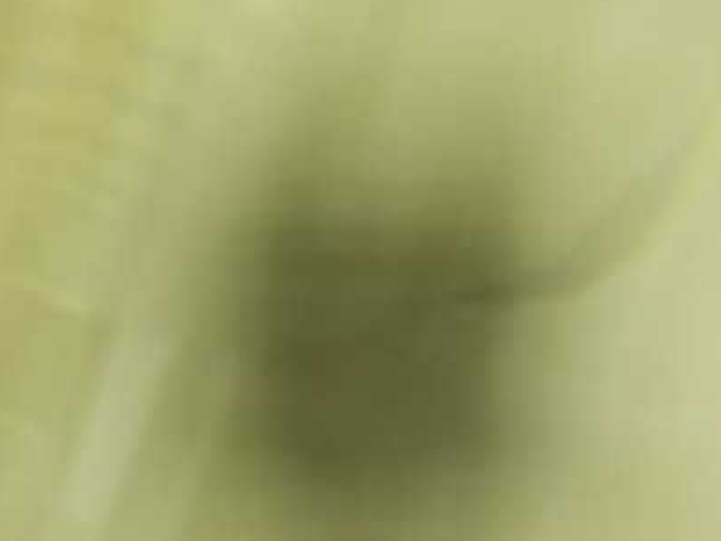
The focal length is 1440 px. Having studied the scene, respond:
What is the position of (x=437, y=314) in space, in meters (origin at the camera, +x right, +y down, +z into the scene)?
(0.009, 0.005, 0.166)

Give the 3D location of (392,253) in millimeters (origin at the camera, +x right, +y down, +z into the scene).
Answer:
(4, -2, 165)

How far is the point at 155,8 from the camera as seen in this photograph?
0.161 m

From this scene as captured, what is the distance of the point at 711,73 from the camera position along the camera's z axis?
16.5 cm

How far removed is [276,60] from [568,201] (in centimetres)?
3.7

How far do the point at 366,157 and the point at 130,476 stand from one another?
0.148ft

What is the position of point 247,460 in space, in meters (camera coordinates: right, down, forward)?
(-0.013, 0.022, 0.167)

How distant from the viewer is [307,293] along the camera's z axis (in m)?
0.165

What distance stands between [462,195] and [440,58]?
1.6 centimetres

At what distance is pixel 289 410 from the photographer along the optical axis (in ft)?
0.546

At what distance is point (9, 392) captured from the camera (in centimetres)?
16.4

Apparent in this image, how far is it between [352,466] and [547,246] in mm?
34

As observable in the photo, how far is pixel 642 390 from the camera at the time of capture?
0.169 m

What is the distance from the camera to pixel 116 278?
0.164 m

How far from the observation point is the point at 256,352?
0.166 meters

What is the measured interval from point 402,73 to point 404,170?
1.1cm

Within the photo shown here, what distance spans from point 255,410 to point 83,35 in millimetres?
46

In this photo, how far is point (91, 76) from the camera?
0.530 ft
